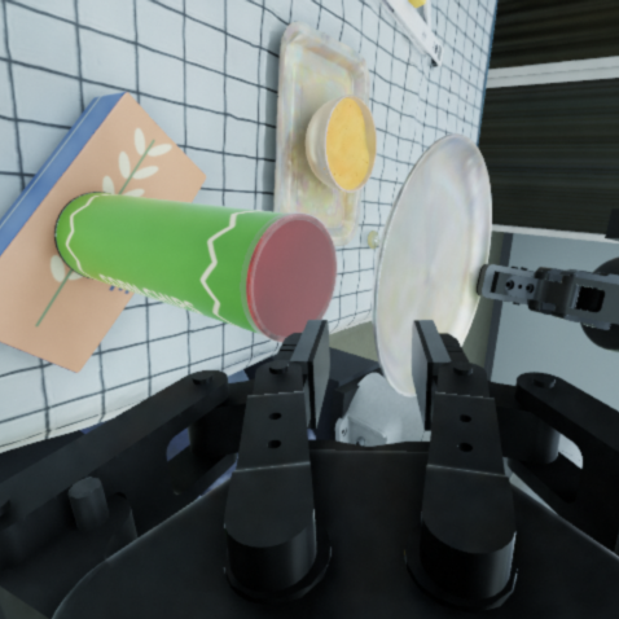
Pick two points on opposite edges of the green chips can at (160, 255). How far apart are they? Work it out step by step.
True span ≈ 6.0 cm
Edges: (151, 297), (173, 200)
Span in pixels = sqrt((173 - 151)^2 + (297 - 200)^2) = 99 px
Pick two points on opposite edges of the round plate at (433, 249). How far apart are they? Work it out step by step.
True span ≈ 13.6 cm
Edges: (401, 394), (461, 134)
Span in pixels = sqrt((461 - 401)^2 + (394 - 134)^2) = 267 px
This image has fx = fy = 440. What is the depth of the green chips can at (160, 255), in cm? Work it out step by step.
Distance from the camera = focal length * true span / span in pixels = 440 * 6.0 / 99 = 26.7 cm
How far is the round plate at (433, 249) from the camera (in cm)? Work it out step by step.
Distance from the camera = focal length * true span / span in pixels = 440 * 13.6 / 267 = 22.4 cm
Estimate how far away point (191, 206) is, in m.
0.25
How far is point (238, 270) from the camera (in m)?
0.20
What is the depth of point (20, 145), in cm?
32.3
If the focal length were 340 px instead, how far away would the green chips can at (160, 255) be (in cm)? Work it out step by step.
Distance from the camera = focal length * true span / span in pixels = 340 * 6.0 / 99 = 20.6 cm
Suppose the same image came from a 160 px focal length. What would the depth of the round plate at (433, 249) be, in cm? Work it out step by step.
Distance from the camera = focal length * true span / span in pixels = 160 * 13.6 / 267 = 8.1 cm
